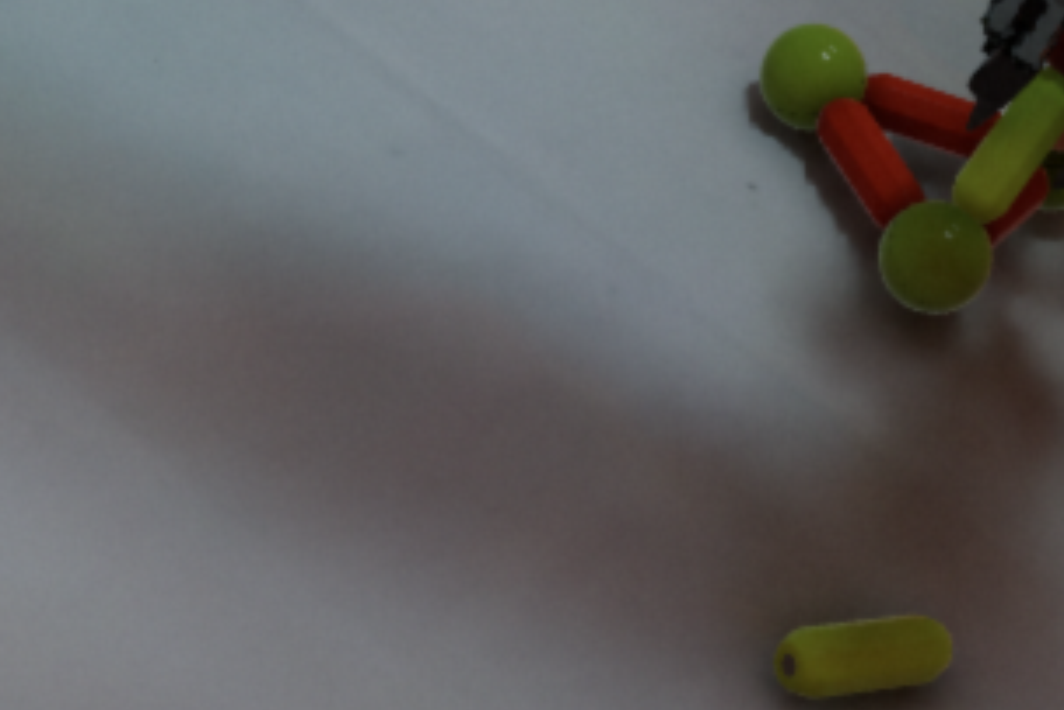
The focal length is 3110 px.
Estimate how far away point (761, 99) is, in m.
1.01
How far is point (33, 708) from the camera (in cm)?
71.1
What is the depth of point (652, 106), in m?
0.98
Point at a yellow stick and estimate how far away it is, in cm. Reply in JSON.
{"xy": [1016, 145], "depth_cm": 93.6}
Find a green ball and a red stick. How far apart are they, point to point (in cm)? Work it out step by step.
Green ball: at (922, 278), depth ≈ 93.5 cm
Red stick: at (887, 194), depth ≈ 95.7 cm
Gap across the image ≈ 2.7 cm
Depth gap = 95.7 - 93.5 = 2.2 cm
Distance = √(gap across the image² + depth gap²) = √(2.7² + 2.2²) = 3.5 cm
